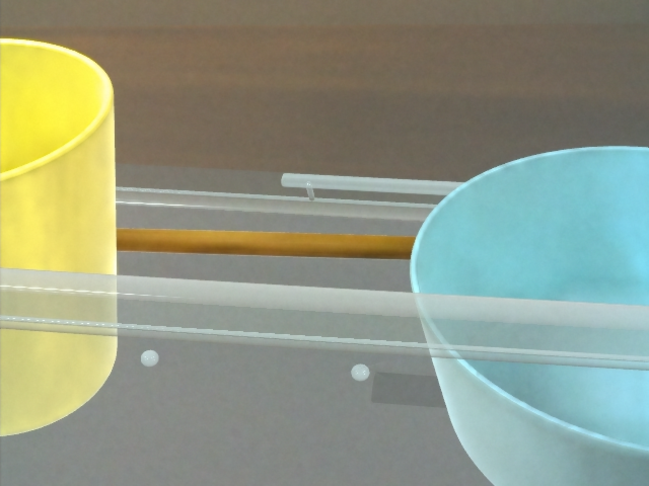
The point at (96, 97) and the light brown wooden chopstick @ (347, 248) sit about 101 mm from each other.
The estimated distance from the point at (451, 209) to the point at (377, 239) is 58 mm.
The point at (514, 166) sits 296 mm from the camera.
Checking the light brown wooden chopstick @ (347, 248) against the point at (64, 170), the one with less depth is the point at (64, 170).
The range from the camera to the point at (96, 97) is 270 mm.
Seen from the camera, the point at (22, 100) lies at a depth of 289 mm.
The distance separating the point at (486, 193) and the point at (22, 100) is roughly 129 mm.
The range from the camera to the point at (451, 209) is 283 mm.
